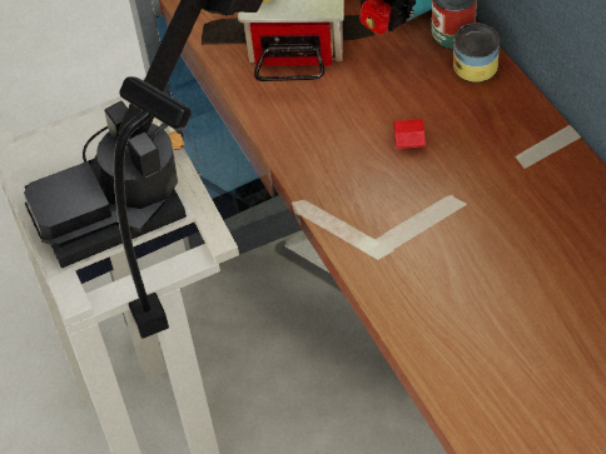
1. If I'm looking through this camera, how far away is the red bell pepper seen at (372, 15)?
approx. 2.14 m
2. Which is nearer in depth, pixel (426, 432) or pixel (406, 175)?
pixel (406, 175)
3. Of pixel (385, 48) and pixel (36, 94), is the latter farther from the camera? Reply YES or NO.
YES
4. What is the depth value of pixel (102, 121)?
approx. 2.21 m
